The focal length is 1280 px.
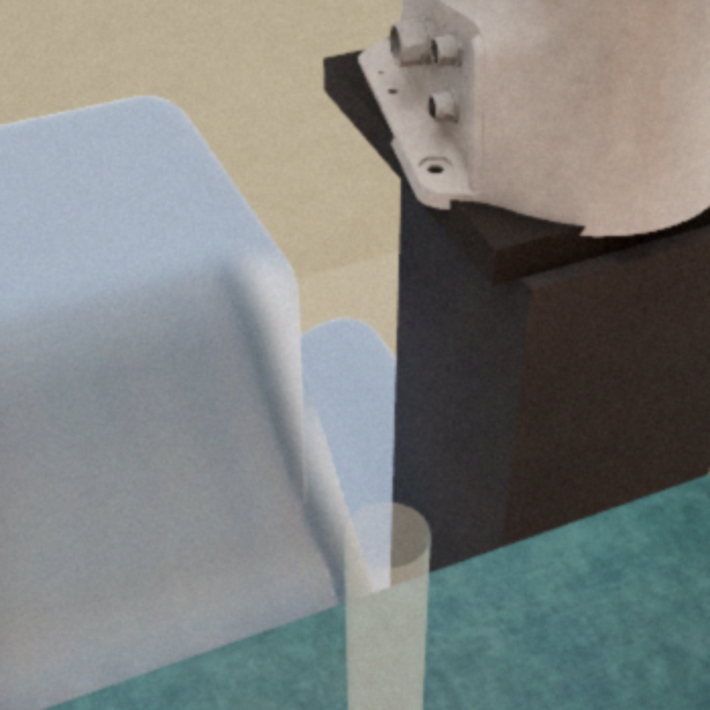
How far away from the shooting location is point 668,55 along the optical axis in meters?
0.564

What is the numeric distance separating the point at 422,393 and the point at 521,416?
0.409 feet

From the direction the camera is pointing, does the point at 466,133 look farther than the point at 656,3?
Yes

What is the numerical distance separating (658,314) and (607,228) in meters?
0.070

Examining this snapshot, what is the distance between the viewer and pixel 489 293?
643 millimetres

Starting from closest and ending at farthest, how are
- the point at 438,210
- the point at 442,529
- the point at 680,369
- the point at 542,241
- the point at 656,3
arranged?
the point at 656,3
the point at 542,241
the point at 438,210
the point at 680,369
the point at 442,529

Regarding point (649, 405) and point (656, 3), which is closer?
point (656, 3)

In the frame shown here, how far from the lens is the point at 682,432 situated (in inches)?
28.42

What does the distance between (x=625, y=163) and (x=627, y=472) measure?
0.207 metres

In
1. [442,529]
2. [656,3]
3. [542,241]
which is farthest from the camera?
[442,529]

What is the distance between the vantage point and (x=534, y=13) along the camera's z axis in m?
0.563

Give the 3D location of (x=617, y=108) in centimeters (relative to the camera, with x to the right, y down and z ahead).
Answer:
(11.7, -11.0, 57.4)

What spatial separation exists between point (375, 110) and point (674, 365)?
208 millimetres

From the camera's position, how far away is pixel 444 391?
735 mm

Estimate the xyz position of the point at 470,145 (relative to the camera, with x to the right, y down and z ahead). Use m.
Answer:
(0.055, -0.099, 0.606)

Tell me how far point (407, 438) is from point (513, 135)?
273 mm

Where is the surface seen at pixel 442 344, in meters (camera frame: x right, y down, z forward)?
(0.049, -0.006, 0.719)

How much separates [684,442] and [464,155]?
0.222 m

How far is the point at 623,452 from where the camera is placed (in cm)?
71.0

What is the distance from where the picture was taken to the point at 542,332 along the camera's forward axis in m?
0.620

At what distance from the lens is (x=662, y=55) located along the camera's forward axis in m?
0.563

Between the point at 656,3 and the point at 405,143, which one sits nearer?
the point at 656,3

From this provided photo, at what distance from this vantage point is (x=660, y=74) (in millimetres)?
568
